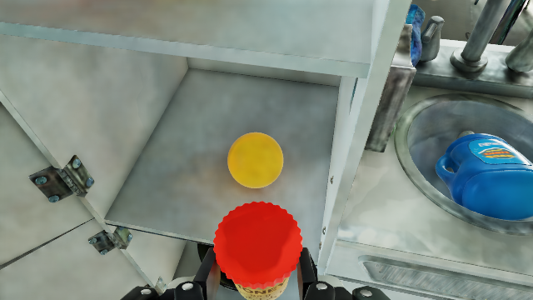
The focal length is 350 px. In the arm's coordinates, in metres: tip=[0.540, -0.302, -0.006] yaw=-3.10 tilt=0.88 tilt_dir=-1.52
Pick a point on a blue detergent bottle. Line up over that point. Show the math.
Blue detergent bottle: at (501, 192)
Going straight down, the gripper lands at: (259, 282)
Offset right in the image ≈ 0.192 m
Offset up in the image ≈ 0.069 m
Image right, in the arm's axes = (cos(yaw), sin(yaw)) = (cos(-3.10), sin(-3.10)) = (-0.999, -0.042)
Image up, in the arm's axes = (-sin(yaw), cos(yaw)) = (0.042, -0.999)
Move = offset right × image right + offset up × image up = 0.192 × (-0.999, -0.042) + 0.069 × (0.042, -0.999) = (-0.189, -0.077) m
New position = tip + move = (0.540, -0.302) + (-0.189, -0.077) = (0.351, -0.379) m
Distance to move = √((-0.189)² + (-0.077)²) = 0.204 m
Lined up before the move (within 0.02 m)? 0.204 ≥ 0.02, so no
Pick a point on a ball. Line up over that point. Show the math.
Ball: at (248, 166)
Going straight down, the gripper lands at: (259, 282)
Offset right in the image ≈ -0.014 m
Offset up in the image ≈ 0.140 m
Image right, in the arm's axes = (cos(yaw), sin(yaw)) = (cos(-3.10), sin(-3.10)) = (-0.999, -0.042)
Image up, in the arm's axes = (-sin(yaw), cos(yaw)) = (0.042, -0.999)
Move = offset right × image right + offset up × image up = -0.014 × (-0.999, -0.042) + 0.140 × (0.042, -0.999) = (0.020, -0.139) m
New position = tip + move = (0.540, -0.302) + (0.020, -0.139) = (0.560, -0.441) m
Distance to move = √(0.020² + (-0.139)²) = 0.140 m
Lined up before the move (within 0.02 m)? 0.140 ≥ 0.02, so no
